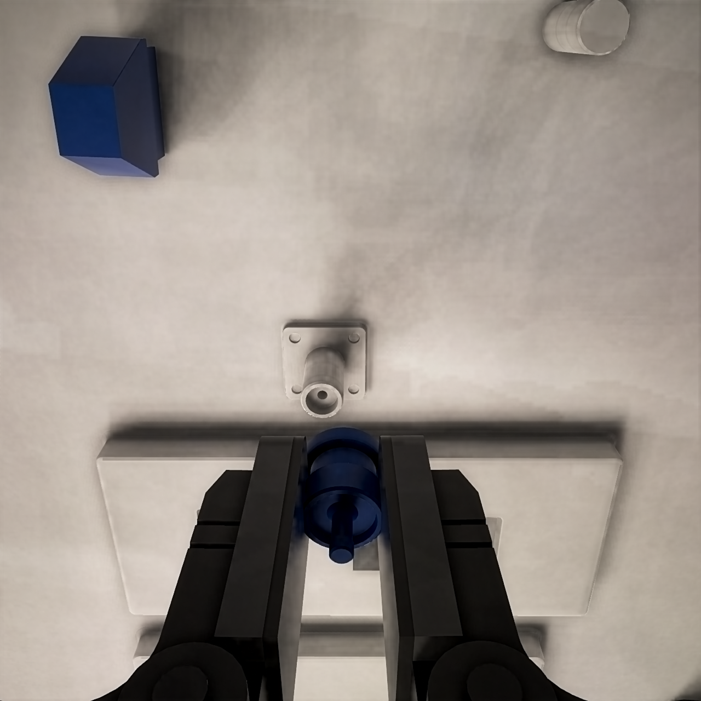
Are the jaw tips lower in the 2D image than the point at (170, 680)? No.
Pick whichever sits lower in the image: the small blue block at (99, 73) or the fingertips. In the image, the fingertips appear lower than the small blue block at (99, 73).
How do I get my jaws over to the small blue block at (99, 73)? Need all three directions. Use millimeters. 34 millimeters to the left, 59 millimeters up and 25 millimeters forward in the hand's frame.
